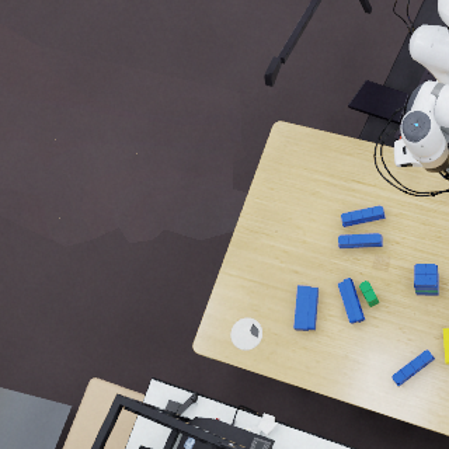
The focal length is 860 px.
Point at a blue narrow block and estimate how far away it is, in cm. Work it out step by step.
Pixel: (403, 375)
Endpoints: (394, 382), (431, 353)
Size in the image = √((431 − 394)² + (382 − 353)²) = 47 px
Actual size ≈ 12.7 cm
Depth = focal length × actual size / size in the image = 860 × 12.7 / 47 = 232.4 cm
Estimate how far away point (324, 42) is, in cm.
362.4
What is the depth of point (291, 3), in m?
3.72
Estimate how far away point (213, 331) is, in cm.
250.2
